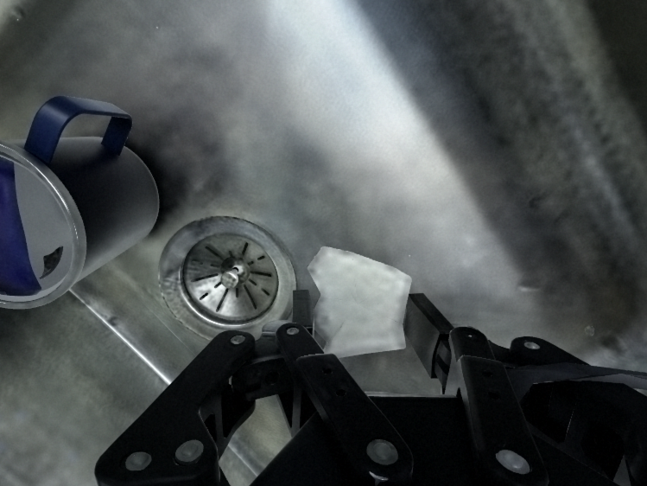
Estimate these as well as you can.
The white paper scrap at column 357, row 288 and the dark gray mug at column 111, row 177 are 16.7 centimeters apart.
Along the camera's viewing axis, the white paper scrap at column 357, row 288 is 16.4 centimeters out.
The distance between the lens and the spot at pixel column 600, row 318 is 30.2 centimeters.
